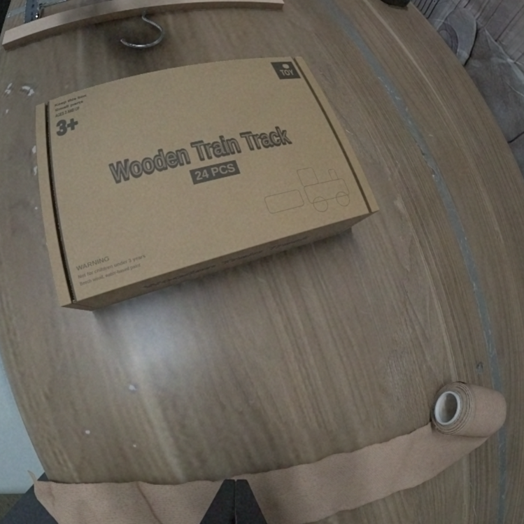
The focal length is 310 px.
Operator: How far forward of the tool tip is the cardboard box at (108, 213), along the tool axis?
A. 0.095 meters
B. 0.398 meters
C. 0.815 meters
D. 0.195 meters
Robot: A
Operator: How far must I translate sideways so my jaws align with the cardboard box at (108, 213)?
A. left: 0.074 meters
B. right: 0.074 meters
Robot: A
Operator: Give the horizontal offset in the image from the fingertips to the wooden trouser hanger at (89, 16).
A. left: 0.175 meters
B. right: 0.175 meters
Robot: A
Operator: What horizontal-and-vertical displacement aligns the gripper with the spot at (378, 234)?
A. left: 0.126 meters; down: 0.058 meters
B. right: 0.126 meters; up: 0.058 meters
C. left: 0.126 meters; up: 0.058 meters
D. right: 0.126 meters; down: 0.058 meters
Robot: B
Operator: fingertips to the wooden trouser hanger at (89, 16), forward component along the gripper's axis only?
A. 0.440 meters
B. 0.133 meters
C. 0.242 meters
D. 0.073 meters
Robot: C
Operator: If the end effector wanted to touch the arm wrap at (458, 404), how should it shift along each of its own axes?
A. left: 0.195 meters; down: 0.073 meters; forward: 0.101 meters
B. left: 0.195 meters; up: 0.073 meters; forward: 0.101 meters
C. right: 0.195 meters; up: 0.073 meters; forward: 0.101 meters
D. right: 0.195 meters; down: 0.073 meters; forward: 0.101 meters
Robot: D
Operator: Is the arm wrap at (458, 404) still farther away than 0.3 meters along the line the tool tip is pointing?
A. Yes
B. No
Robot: B
